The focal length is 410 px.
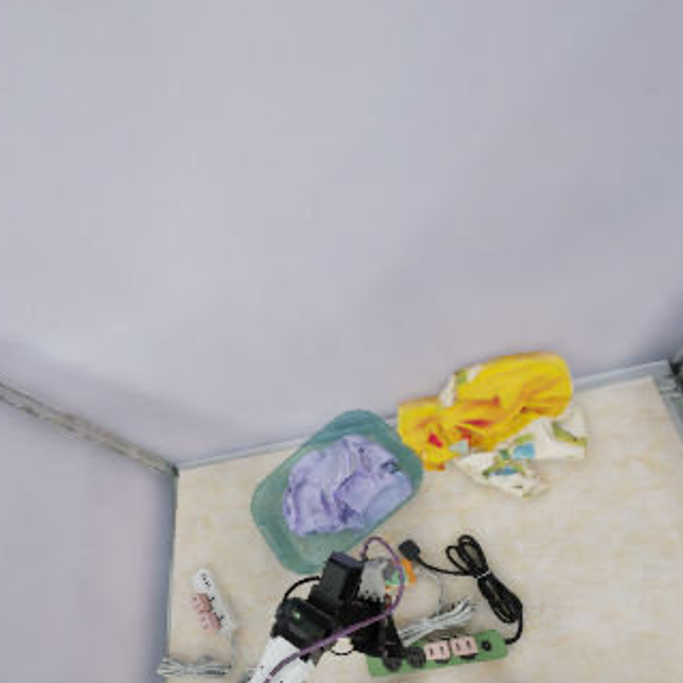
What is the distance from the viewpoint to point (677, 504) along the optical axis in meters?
0.791

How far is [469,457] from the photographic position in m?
0.856

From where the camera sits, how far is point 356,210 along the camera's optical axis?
570 mm

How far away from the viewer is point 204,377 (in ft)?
2.576

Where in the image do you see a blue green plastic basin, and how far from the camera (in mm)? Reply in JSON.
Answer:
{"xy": [317, 547], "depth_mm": 858}

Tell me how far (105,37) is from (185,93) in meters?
0.072

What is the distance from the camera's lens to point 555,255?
689 mm

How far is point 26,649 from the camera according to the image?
1.713ft

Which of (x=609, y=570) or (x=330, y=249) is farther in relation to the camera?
(x=609, y=570)

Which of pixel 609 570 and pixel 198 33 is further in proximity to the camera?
pixel 609 570

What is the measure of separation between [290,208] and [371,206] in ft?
0.324

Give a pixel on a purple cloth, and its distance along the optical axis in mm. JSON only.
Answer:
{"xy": [362, 497], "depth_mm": 855}

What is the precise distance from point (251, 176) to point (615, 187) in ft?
1.399

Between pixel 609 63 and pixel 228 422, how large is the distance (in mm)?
809

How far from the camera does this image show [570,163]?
0.578m

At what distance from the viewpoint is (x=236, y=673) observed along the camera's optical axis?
2.380 ft

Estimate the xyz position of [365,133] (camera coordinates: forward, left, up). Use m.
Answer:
(0.502, -0.007, 0.192)

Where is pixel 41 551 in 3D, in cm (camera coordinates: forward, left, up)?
(62.6, 59.7, -41.5)

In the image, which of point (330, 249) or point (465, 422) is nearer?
point (330, 249)
